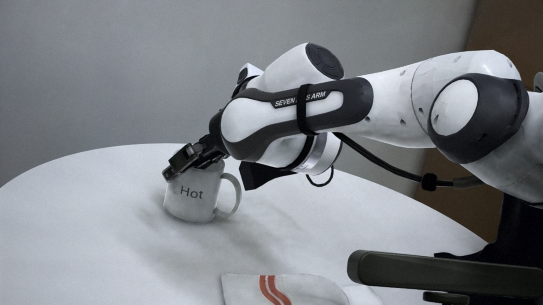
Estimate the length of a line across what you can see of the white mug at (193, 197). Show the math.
True size ≈ 13.0 cm
Edges: (163, 206), (240, 184)
Size in the image = sqrt((240 - 163)^2 + (206 - 184)^2) = 80 px
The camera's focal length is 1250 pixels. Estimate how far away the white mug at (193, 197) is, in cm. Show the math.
Distance = focal length * true size / size in the image = 1250 * 13.0 / 80 = 203.1 cm
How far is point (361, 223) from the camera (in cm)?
212.0
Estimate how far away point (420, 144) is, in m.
1.572
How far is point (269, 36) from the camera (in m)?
2.639
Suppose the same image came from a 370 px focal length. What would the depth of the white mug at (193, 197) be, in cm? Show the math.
Distance = focal length * true size / size in the image = 370 * 13.0 / 80 = 60.1 cm
